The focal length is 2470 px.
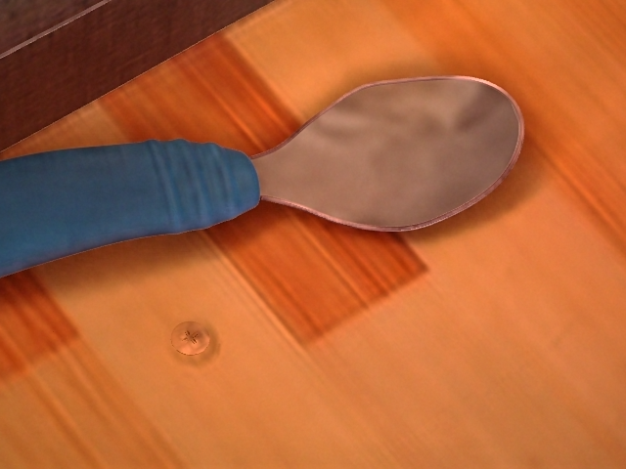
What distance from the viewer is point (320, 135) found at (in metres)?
0.470

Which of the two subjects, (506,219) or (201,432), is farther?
(506,219)

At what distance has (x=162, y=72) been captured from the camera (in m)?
0.479

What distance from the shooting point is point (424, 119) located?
0.473 meters

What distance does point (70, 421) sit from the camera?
43.6 centimetres

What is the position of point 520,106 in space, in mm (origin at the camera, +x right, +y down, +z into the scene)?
(40, -25, 482)

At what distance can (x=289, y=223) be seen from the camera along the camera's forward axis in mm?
463

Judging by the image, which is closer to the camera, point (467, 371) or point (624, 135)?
point (467, 371)

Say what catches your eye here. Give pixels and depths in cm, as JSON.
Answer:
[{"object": "blue handled spoon", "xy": [329, 169], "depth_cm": 46.7}]

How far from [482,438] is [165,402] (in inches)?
2.24

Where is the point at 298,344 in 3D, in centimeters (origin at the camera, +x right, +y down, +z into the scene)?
(-0.3, 2.0, 44.9)

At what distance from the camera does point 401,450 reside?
439 millimetres

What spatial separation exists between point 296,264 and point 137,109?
1.79 inches

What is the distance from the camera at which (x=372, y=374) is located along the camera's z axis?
44.7cm

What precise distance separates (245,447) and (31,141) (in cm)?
7.6

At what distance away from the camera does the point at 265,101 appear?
477mm

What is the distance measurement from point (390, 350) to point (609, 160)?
62 millimetres
